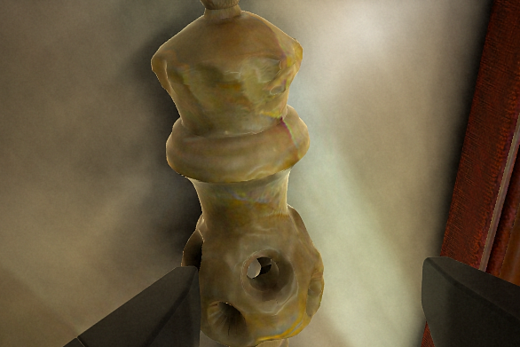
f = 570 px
Prompt: How far is it from the fingertips to pixel (410, 346) in centimetres?
Response: 8.8 centimeters, roughly.

Prompt: gripper has to go right for pixel (16, 256)? Answer yes or no.
Response: No

Prompt: Pixel (405, 99): still ahead of the fingertips after they advance 2 centimeters in the direction they face? Answer yes or no.
Response: Yes

